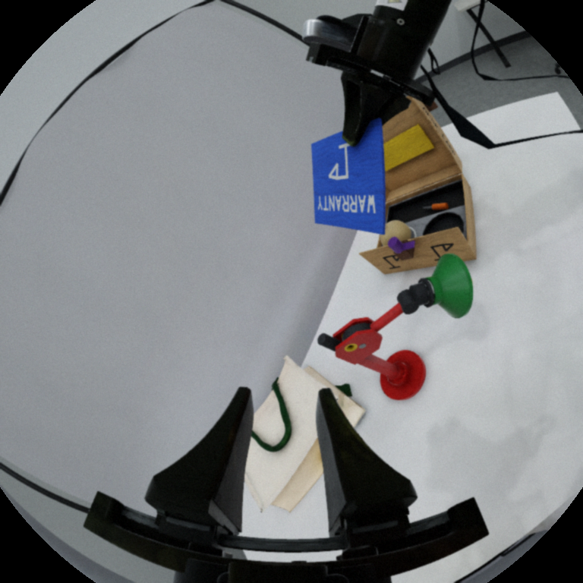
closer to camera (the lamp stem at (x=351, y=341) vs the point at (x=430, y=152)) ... the lamp stem at (x=351, y=341)
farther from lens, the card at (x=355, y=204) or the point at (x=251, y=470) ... the point at (x=251, y=470)
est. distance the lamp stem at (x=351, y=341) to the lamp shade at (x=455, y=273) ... 14.1 cm
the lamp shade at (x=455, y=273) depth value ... 21.3 cm
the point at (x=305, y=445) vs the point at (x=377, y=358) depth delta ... 4.9 cm
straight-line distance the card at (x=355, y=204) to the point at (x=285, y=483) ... 47.5 cm
